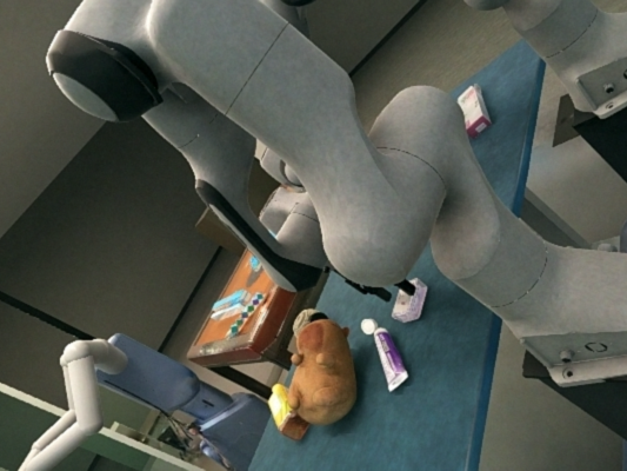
Q1. I need to know: is the toothpaste tube @ <391, 370> over 200 cm from the camera? Format: JSON
A1. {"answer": false}

Q2. Which has the lower depth value, the spot at pixel <621, 53> or the tan capybara plush @ <309, 395>? Format: JSON
A2. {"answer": "spot at pixel <621, 53>"}

Q3. How far is the spot at pixel <394, 106> from where the picture was taken in cm? Format: JSON
A3. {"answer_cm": 50.0}

